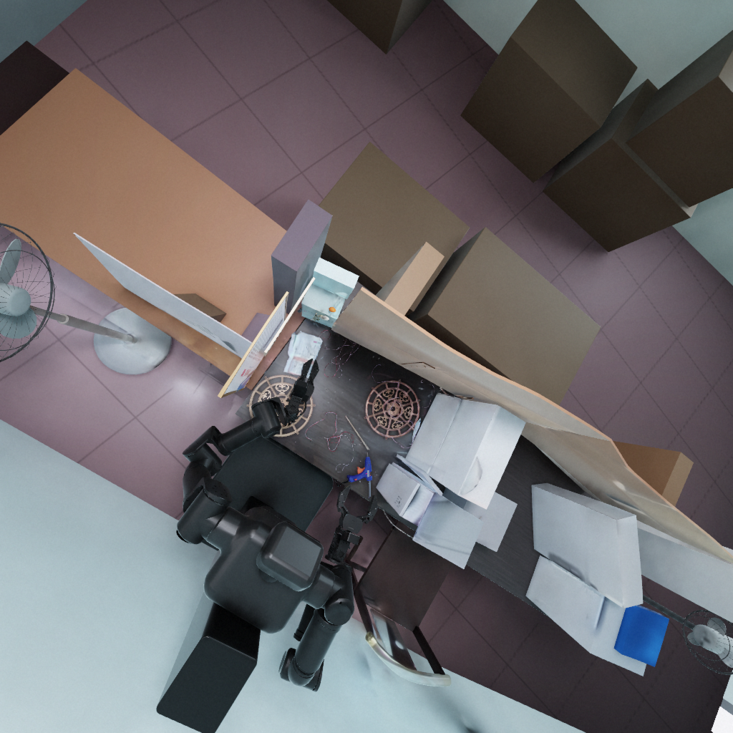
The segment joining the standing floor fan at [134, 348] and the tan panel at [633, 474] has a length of 240 centimeters.
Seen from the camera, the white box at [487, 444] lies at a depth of 114 centimeters.
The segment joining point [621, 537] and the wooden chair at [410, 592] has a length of 111 centimeters.
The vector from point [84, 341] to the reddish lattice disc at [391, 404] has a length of 181 centimeters.
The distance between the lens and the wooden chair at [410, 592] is 182 centimeters.
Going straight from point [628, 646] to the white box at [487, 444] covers 105 centimeters.
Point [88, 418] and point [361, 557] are 186 centimeters apart.
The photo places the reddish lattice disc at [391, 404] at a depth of 153 centimeters.
